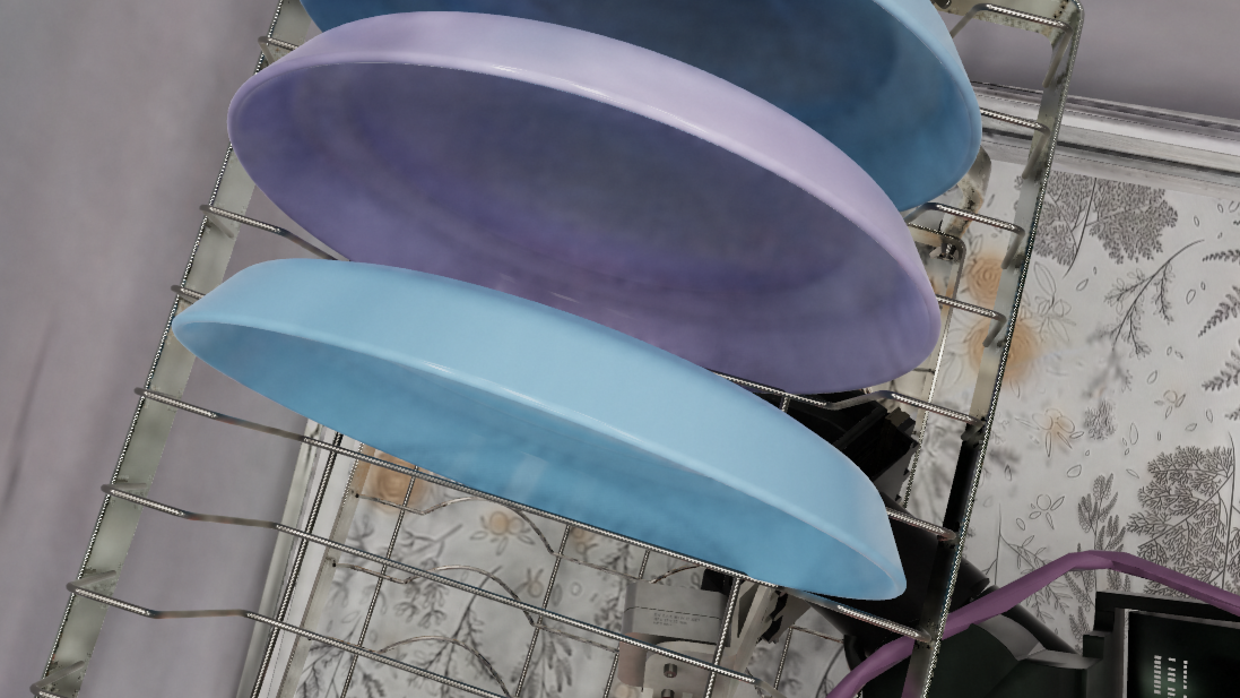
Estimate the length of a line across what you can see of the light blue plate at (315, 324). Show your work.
Physical size ≈ 16.2 cm
Opposite edges: (205, 295), (889, 523)
Size in the image = √((889 − 205)² + (523 − 295)²) = 721 px
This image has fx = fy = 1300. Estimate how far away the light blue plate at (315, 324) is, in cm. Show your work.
Depth = focal length × physical size / size in the image = 1300 × 16.2 / 721 = 29.2 cm
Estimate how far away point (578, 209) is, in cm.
39.3
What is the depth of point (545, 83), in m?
0.270
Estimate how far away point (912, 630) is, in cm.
34.4
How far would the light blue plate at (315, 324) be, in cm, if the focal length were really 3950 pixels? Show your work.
Depth = focal length × physical size / size in the image = 3950 × 16.2 / 721 = 88.8 cm
